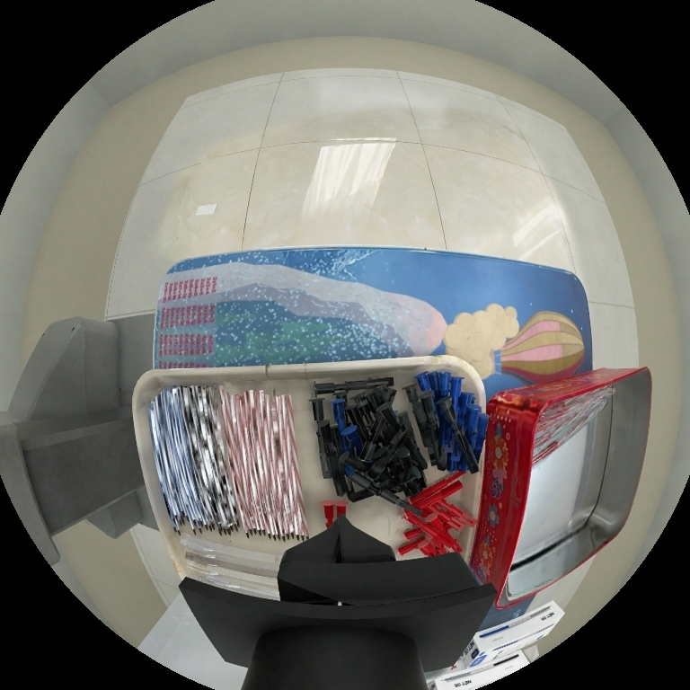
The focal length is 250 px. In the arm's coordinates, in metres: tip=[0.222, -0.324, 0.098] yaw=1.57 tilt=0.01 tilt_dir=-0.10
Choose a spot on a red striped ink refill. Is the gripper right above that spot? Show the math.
Red striped ink refill: pixel (262, 508)
Where the gripper would land: (340, 513)
Error right in the picture ≈ -0.059 m
Error up in the picture ≈ -0.004 m
Picture right, in the arm's axes = (cos(yaw), sin(yaw)) = (cos(1.57), sin(1.57)) = (0.001, 1.000)
Picture up, in the arm's axes = (-sin(yaw), cos(yaw)) = (-1.000, 0.001)
Move = error right · picture right + error up · picture up = -0.059 · (0.001, 1.000) + (-0.004) · (-1.000, 0.001) = (0.004, -0.059) m
New position = tip + move = (0.222, -0.324) + (0.004, -0.059) = (0.226, -0.383) m
Length of the move = √(0.004² + (-0.059)²) = 0.059 m
Lined up (within 0.02 m)? 0.059 ≥ 0.02, so no
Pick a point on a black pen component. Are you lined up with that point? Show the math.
Black pen component: pixel (335, 474)
Where the gripper would land: (340, 513)
Error right in the picture ≈ -0.004 m
Error up in the picture ≈ 0.033 m
Picture right, in the arm's axes = (cos(yaw), sin(yaw)) = (cos(1.57), sin(1.57)) = (0.001, 1.000)
Picture up, in the arm's axes = (-sin(yaw), cos(yaw)) = (-1.000, 0.001)
Move = error right · picture right + error up · picture up = -0.004 · (0.001, 1.000) + 0.033 · (-1.000, 0.001) = (-0.033, -0.004) m
New position = tip + move = (0.222, -0.324) + (-0.033, -0.004) = (0.189, -0.328) m
Length of the move = √((-0.033)² + (-0.004)²) = 0.033 m
Lined up (within 0.02 m)? 0.033 ≥ 0.02, so no
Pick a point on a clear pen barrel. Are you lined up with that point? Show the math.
Clear pen barrel: pixel (226, 579)
Where the gripper would land: (340, 513)
Error right in the picture ≈ -0.108 m
Error up in the picture ≈ -0.099 m
Picture right, in the arm's axes = (cos(yaw), sin(yaw)) = (cos(1.57), sin(1.57)) = (0.001, 1.000)
Picture up, in the arm's axes = (-sin(yaw), cos(yaw)) = (-1.000, 0.001)
Move = error right · picture right + error up · picture up = -0.108 · (0.001, 1.000) + (-0.099) · (-1.000, 0.001) = (0.099, -0.108) m
New position = tip + move = (0.222, -0.324) + (0.099, -0.108) = (0.321, -0.432) m
Length of the move = √(0.099² + (-0.108)²) = 0.147 m
Lined up (within 0.02 m)? 0.147 ≥ 0.02, so no
